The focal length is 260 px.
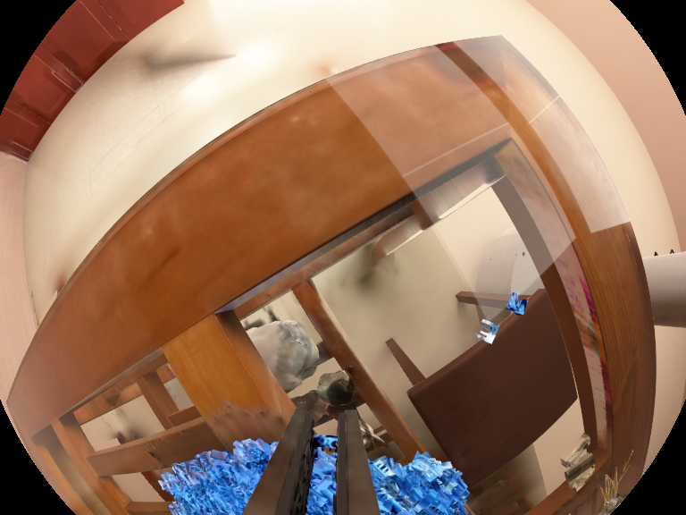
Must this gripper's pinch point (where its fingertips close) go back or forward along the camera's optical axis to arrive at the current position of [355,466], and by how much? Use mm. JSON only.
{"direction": "back", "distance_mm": 30}

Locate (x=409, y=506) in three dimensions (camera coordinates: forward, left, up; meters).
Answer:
(0.086, -0.035, -0.131)

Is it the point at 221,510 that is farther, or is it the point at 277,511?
the point at 221,510

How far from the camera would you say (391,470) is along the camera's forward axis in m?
0.094

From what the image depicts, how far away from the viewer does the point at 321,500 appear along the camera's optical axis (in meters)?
0.087

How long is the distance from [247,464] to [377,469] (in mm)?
68

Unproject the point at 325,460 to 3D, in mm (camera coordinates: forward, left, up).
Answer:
(98, 9, -100)

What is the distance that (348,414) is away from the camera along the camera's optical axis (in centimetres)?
7.6

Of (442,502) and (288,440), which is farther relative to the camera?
(442,502)

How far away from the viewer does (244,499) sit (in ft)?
0.292

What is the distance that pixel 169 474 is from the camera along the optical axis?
0.326ft

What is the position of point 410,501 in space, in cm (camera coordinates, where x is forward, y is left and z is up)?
(8.7, -3.5, -12.7)

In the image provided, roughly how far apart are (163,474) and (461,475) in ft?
0.640

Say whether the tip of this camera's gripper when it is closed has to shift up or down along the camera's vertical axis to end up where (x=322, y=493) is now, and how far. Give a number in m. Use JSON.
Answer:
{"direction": "down", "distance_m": 0.052}

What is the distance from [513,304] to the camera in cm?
10.6

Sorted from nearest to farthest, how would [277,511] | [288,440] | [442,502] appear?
[277,511]
[288,440]
[442,502]

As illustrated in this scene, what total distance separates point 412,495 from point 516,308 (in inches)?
4.43

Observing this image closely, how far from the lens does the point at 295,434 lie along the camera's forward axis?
0.063 m

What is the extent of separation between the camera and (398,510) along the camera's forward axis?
81 millimetres

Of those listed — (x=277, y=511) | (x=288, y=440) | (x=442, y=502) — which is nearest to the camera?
(x=277, y=511)

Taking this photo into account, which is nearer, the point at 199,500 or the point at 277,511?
the point at 277,511

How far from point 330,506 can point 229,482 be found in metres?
0.058

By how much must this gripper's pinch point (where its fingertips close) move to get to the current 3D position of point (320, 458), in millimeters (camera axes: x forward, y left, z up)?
(19, 5, -32)

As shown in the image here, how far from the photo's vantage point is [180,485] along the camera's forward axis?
0.303 feet

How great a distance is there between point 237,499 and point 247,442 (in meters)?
0.046

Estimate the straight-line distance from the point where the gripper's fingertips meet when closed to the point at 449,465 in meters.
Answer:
0.083
